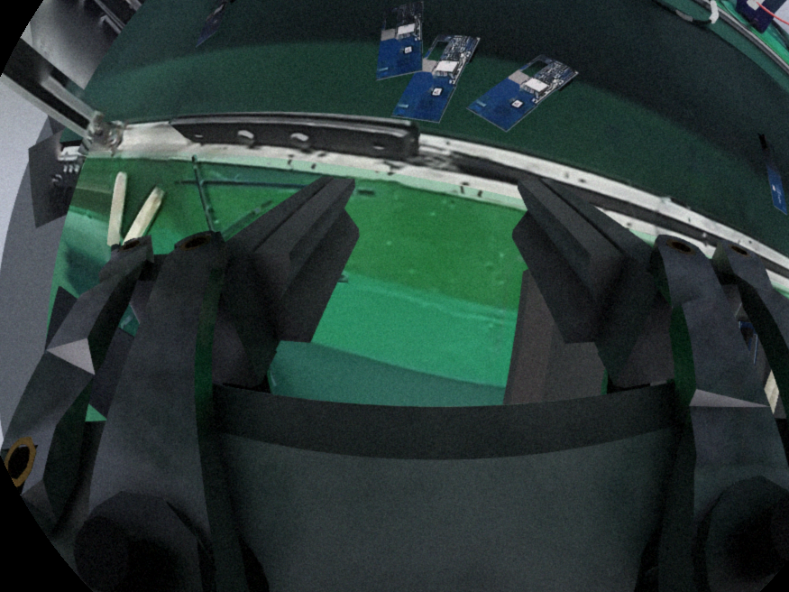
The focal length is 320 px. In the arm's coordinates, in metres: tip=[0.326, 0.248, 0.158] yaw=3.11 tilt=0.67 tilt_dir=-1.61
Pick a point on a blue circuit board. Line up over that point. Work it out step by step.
Blue circuit board: at (401, 61)
Where the gripper would land: (432, 253)
Error right in the picture ≈ -0.025 m
Error up in the picture ≈ 0.150 m
Picture right, in the arm's axes = (cos(yaw), sin(yaw)) = (cos(3.11), sin(3.11)) = (-1.000, 0.032)
Picture up, in the arm's axes = (-sin(yaw), cos(yaw)) = (-0.032, -1.000)
Move = error right · picture right + error up · picture up = -0.025 · (-1.000, 0.032) + 0.150 · (-0.032, -1.000) = (0.020, -0.151) m
Target = tip + move = (0.326, 0.248) + (0.020, -0.151) = (0.346, 0.097) m
Distance to move = √(0.020² + (-0.151)²) = 0.152 m
Already lined up (within 0.02 m)? 0.152 ≥ 0.02, so no
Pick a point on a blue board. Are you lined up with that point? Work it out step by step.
Blue board: at (416, 98)
Where the gripper would land: (432, 253)
Error right in the picture ≈ -0.013 m
Error up in the picture ≈ 0.113 m
Picture right, in the arm's axes = (cos(yaw), sin(yaw)) = (cos(3.11), sin(3.11)) = (-1.000, 0.032)
Picture up, in the arm's axes = (-sin(yaw), cos(yaw)) = (-0.032, -1.000)
Move = error right · picture right + error up · picture up = -0.013 · (-1.000, 0.032) + 0.113 · (-0.032, -1.000) = (0.009, -0.113) m
Target = tip + move = (0.326, 0.248) + (0.009, -0.113) = (0.335, 0.135) m
Distance to move = √(0.009² + (-0.113)²) = 0.113 m
Lined up (within 0.02 m)? 0.113 ≥ 0.02, so no
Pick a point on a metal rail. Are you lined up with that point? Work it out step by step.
Metal rail: at (666, 217)
Where the gripper would land: (432, 253)
Error right in the picture ≈ 0.179 m
Error up in the picture ≈ 0.032 m
Picture right, in the arm's axes = (cos(yaw), sin(yaw)) = (cos(3.11), sin(3.11)) = (-1.000, 0.032)
Picture up, in the arm's axes = (-sin(yaw), cos(yaw)) = (-0.032, -1.000)
Move = error right · picture right + error up · picture up = 0.179 · (-1.000, 0.032) + 0.032 · (-0.032, -1.000) = (-0.180, -0.026) m
Target = tip + move = (0.326, 0.248) + (-0.180, -0.026) = (0.146, 0.222) m
Distance to move = √((-0.180)² + (-0.026)²) = 0.182 m
Lined up (within 0.02 m)? 0.182 ≥ 0.02, so no
